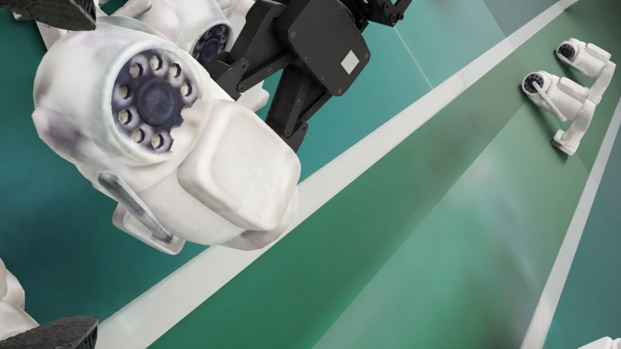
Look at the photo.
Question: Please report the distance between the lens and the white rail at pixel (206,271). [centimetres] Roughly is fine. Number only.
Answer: 59

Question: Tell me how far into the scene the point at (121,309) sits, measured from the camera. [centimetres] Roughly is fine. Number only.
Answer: 51

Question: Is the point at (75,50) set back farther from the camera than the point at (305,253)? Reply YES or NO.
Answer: NO.

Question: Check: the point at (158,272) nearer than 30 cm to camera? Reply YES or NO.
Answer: NO.

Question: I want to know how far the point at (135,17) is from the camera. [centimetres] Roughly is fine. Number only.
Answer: 46

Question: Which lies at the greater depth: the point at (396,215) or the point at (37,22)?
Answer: point at (396,215)

